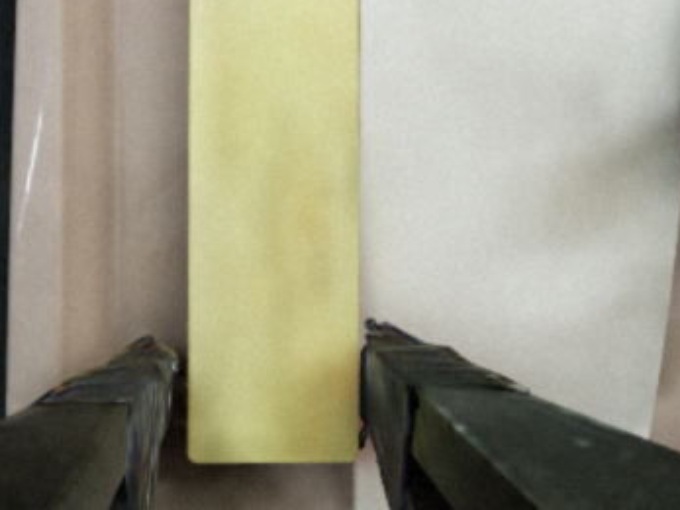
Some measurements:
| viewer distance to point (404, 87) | 5.9 inches |
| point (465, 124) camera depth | 6.0 inches |
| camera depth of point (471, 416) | 4.3 inches |
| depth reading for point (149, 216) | 6.1 inches |
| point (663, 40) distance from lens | 6.2 inches |
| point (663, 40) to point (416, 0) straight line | 1.5 inches |
